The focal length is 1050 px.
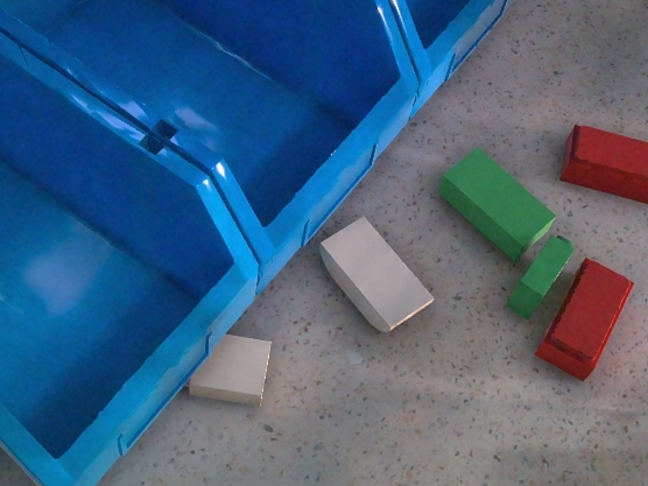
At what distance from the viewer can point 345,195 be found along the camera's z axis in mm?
606

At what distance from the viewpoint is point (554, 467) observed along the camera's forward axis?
56.7 cm

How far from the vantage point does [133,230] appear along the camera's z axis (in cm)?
57.7

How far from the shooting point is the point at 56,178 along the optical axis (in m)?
0.592

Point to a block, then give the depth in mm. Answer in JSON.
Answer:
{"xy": [379, 275], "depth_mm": 586}

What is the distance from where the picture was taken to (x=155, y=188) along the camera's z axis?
1.720 ft

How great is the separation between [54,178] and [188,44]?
14.0 centimetres

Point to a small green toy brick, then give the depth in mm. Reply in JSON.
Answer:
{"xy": [546, 258], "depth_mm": 594}

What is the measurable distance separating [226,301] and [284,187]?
0.410ft

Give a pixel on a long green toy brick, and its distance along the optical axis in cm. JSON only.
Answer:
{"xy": [491, 213], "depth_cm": 61.4}

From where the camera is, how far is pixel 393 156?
0.656 meters

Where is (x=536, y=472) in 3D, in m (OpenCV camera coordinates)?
(0.115, 0.124, 0.565)

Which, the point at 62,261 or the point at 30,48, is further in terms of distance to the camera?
the point at 62,261

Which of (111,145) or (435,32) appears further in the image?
(435,32)

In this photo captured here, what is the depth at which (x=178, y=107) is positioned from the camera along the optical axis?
0.653 meters

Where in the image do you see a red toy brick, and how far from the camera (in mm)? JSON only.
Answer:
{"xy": [615, 162], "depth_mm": 642}

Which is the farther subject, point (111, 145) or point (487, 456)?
point (487, 456)

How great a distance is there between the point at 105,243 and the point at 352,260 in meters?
0.141

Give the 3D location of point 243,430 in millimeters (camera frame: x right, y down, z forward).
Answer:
(-43, 100, 560)

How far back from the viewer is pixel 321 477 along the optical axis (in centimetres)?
55.2

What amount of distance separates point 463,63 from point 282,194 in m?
0.163
